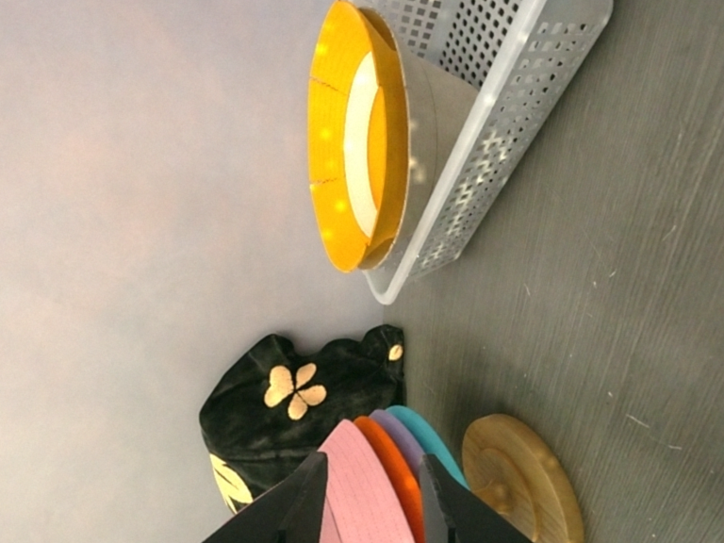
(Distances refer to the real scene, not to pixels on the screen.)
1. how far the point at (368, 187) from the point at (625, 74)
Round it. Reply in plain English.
I get 11 in.
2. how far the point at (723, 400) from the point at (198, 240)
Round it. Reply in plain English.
I get 23 in.
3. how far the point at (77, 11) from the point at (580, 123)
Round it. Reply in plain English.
I get 20 in.
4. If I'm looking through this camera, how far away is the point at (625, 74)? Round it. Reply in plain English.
10 in, roughly.
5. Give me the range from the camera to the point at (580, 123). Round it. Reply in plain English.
Maybe 11 in.
